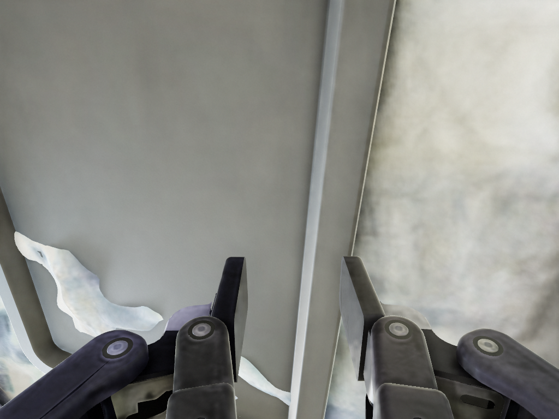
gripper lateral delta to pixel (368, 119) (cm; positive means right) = 3
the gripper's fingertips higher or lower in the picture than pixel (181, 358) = higher
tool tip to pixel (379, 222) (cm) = 6
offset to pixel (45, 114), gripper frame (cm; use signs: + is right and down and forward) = -13, -5, 9
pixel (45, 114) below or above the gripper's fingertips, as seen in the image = above
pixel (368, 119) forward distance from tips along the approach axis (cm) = 2
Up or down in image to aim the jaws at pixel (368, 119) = up
